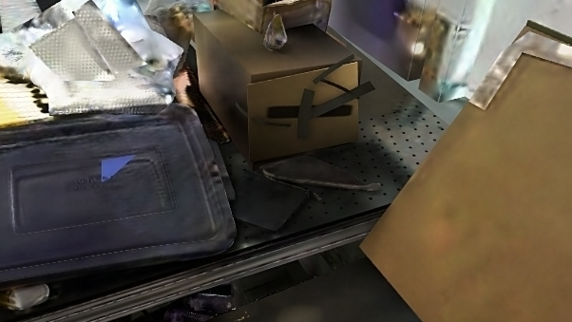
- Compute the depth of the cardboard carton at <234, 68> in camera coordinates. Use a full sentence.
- From the viewpoint of this photo, the cardboard carton at <234, 68> is 754 mm away.
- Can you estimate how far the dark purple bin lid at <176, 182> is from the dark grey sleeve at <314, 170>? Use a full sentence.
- The dark purple bin lid at <176, 182> lies at a distance from the dark grey sleeve at <314, 170> of about 217 mm.
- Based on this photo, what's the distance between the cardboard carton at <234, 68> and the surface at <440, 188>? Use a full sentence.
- A string stretched from the cardboard carton at <234, 68> to the surface at <440, 188> would measure 350 mm.
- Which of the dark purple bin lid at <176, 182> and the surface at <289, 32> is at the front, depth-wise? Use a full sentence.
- Between the dark purple bin lid at <176, 182> and the surface at <289, 32>, the one more in the foreground is the dark purple bin lid at <176, 182>.
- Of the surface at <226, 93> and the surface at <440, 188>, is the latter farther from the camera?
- No
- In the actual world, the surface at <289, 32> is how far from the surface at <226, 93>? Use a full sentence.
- Taking depth into account, the surface at <289, 32> and the surface at <226, 93> are 147 mm apart.
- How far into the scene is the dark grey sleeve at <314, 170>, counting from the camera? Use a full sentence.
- The dark grey sleeve at <314, 170> appears at a camera distance of 783 mm.
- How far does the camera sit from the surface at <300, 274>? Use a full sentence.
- From the lens, the surface at <300, 274> is about 1703 mm away.
